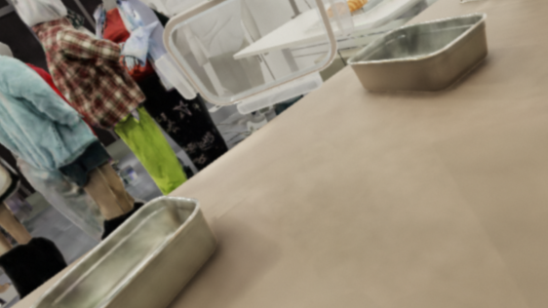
Input: Which sits closer to the camera, the silver metal container seen at (430,49) or the clear plastic lid seen at (254,48), in this frame?
Output: The clear plastic lid, it seems.
Input: I want to know how far the point at (409,134) is from the camera. Measure in millimeters.
Output: 399 mm from the camera.
Input: From where this photo was taken, how far away is the child mannequin seen at (103,57), in millimeters?
Output: It's 2052 mm away.
Input: Tell me how far into the scene the point at (504,250) sits, measured from the camera. Measure in millimeters.
Output: About 227 mm from the camera.
Input: how much farther is the point at (87,54) compared to the point at (221,160)
Measure in millimeters.
Output: The gap is 1370 mm.
Input: How far into the scene is the point at (465,204), counting from the camera, in millimeters?
Output: 275 mm or so.
Input: What's the distance from my viewpoint to the point at (333,46), in millimeters?
Output: Depth: 410 mm.
Input: I'd like the distance from the camera to the point at (140,211). Measure in millimeters.
Output: Around 447 mm.
